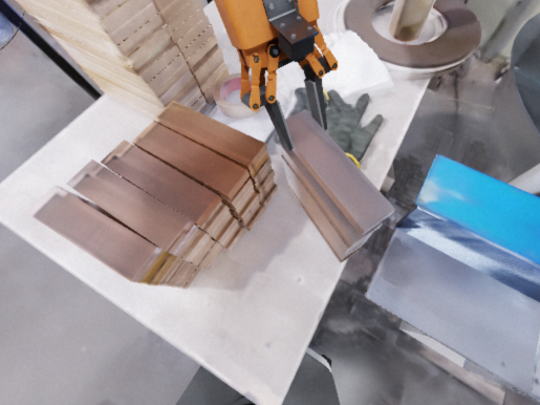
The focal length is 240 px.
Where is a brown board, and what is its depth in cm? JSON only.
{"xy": [343, 180], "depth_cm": 28.2}
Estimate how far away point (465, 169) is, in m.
0.371
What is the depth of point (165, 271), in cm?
32.7
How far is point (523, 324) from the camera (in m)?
0.369
